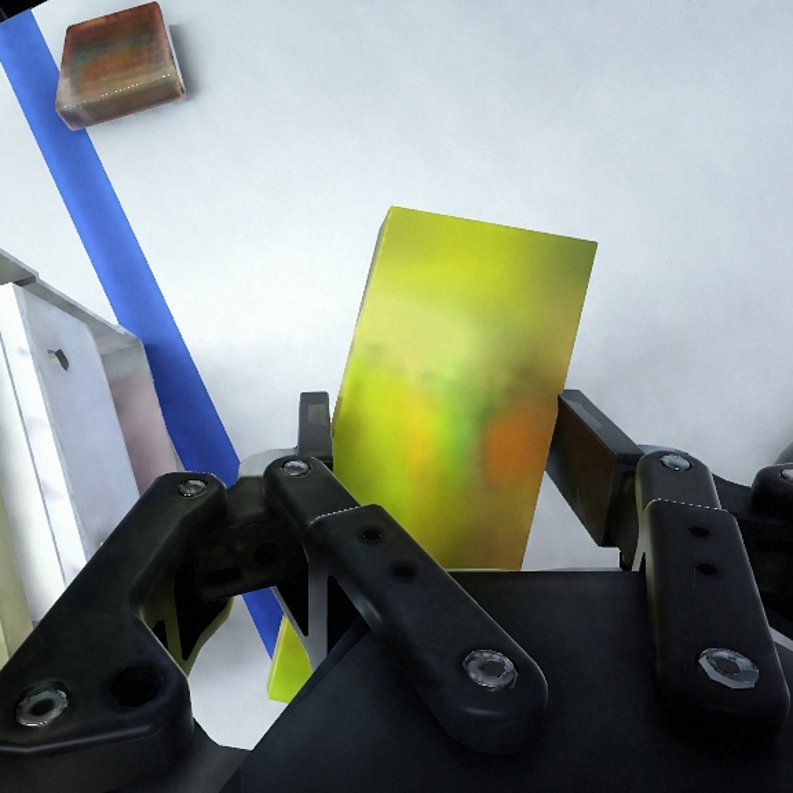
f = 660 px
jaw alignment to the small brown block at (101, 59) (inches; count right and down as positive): -4.9, -3.8
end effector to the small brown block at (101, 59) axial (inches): 6.8
